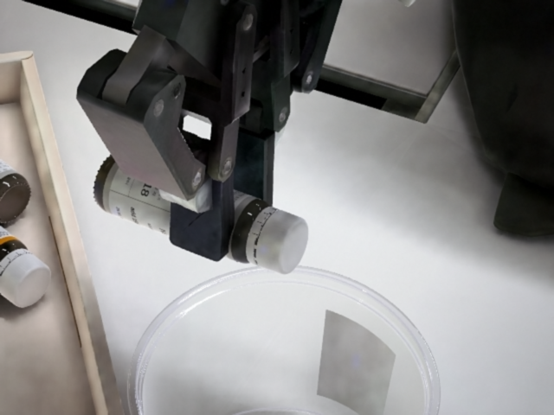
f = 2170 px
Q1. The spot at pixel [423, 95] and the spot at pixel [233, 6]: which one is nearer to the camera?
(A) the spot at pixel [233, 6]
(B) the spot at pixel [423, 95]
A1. A

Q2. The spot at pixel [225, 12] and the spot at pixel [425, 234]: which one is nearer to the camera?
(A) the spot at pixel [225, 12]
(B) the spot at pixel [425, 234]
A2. A

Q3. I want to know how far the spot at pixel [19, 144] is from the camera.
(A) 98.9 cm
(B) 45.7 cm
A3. A

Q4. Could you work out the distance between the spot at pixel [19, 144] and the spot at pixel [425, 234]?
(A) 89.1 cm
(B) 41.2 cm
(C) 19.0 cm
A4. C

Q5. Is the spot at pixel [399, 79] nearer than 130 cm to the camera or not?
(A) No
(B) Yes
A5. B

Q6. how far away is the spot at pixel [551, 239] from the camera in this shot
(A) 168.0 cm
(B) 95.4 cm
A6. B

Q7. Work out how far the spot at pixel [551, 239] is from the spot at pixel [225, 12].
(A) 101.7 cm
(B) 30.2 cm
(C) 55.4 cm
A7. B

